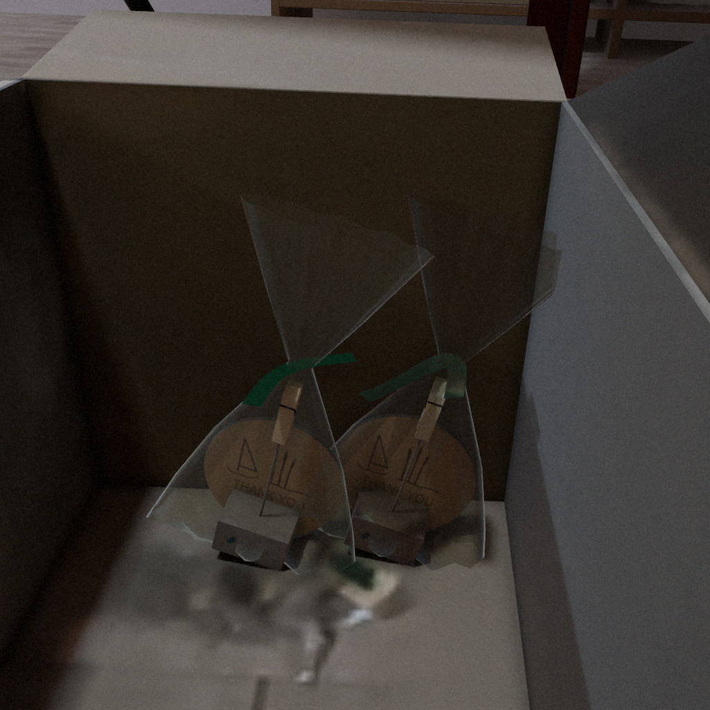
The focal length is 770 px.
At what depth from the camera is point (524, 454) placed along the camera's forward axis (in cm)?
41.0

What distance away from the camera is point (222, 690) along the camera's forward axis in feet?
1.18

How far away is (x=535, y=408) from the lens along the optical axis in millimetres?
382

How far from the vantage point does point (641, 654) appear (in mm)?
202

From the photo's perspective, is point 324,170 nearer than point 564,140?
No

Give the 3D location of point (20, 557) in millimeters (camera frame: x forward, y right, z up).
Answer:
(385, -167, -101)

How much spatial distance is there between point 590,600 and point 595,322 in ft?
0.31

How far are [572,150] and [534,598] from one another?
0.665ft

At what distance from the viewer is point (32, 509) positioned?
396 millimetres

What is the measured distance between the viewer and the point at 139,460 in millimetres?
476

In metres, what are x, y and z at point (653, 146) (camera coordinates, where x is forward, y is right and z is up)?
(0.262, 0.102, 0.071)

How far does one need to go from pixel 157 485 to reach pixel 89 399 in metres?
0.07

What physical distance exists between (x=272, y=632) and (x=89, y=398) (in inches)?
6.88

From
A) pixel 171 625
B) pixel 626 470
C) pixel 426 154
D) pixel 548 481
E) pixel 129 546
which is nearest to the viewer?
pixel 626 470

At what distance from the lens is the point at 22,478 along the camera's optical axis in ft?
1.26

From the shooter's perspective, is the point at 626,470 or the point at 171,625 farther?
the point at 171,625

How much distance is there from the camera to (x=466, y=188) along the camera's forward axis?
1.233ft
